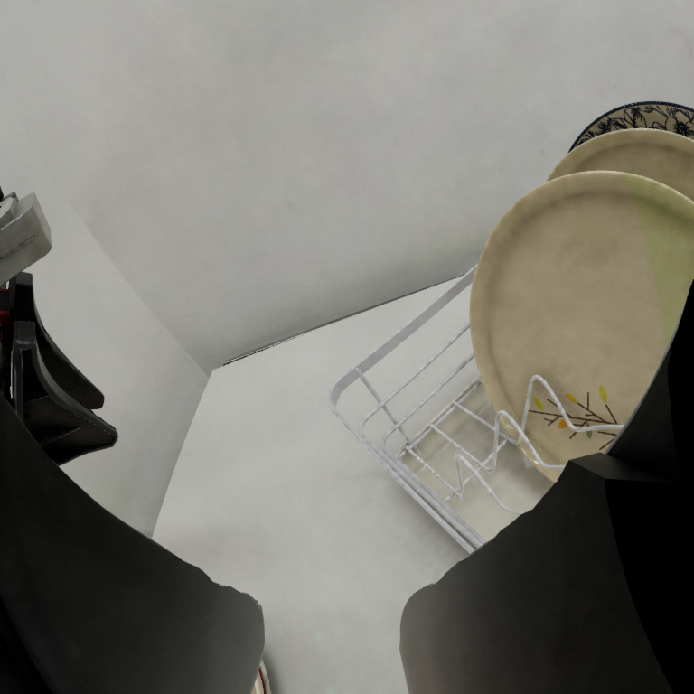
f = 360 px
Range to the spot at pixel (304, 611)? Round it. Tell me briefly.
It's about 11 in away.
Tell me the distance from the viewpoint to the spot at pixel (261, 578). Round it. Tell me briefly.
Estimated at 12 in.
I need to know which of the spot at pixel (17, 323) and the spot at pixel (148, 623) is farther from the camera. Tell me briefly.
The spot at pixel (17, 323) lies farther out.
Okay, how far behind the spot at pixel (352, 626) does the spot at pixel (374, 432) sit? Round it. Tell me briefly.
I'd say 6 in.
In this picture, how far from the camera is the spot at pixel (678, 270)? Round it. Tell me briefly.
I'd estimate 5 in.
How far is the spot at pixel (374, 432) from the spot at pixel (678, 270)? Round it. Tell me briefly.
roughly 13 in
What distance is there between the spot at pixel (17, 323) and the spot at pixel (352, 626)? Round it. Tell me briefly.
It's about 13 in.
